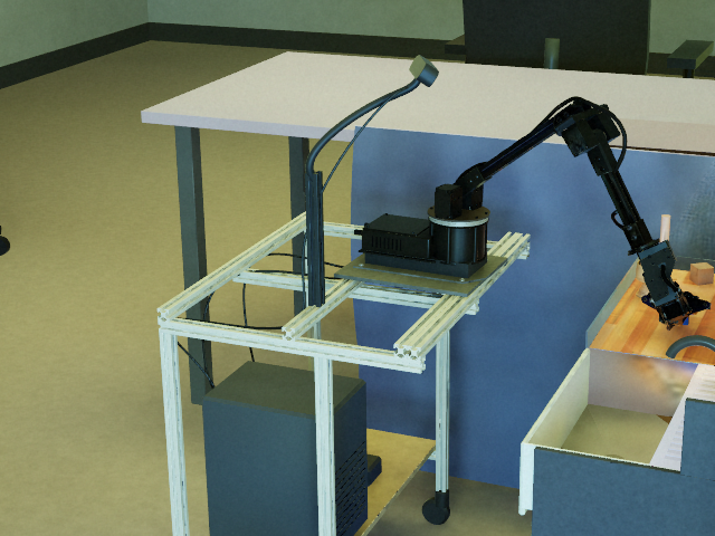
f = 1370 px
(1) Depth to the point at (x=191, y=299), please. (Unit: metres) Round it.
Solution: 2.1
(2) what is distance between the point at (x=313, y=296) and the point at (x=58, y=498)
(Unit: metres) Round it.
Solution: 1.0
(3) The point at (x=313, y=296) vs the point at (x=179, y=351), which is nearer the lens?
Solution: point at (x=313, y=296)
